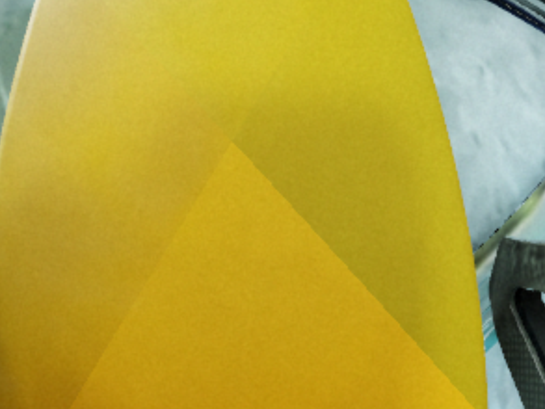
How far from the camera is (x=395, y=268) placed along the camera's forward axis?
6.7 centimetres

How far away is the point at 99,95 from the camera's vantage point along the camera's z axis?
0.069 metres

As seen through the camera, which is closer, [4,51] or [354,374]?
[354,374]

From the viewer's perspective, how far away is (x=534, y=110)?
0.505 ft

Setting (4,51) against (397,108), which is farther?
(4,51)

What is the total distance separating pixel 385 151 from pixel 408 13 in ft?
0.111

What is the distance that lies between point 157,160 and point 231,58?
0.91 inches

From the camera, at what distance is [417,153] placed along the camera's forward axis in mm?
74

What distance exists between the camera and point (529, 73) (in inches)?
6.28

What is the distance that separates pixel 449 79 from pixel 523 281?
0.099 metres

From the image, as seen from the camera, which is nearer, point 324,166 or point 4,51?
point 324,166

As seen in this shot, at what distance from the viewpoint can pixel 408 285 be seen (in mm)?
67

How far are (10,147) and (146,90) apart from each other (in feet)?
0.082

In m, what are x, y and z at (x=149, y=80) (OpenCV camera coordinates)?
(-0.021, -0.021, 0.071)

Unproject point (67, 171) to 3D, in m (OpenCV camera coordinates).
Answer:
(-0.032, -0.005, 0.064)

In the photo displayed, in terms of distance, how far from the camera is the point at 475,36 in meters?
0.161

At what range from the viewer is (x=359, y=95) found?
7.6cm
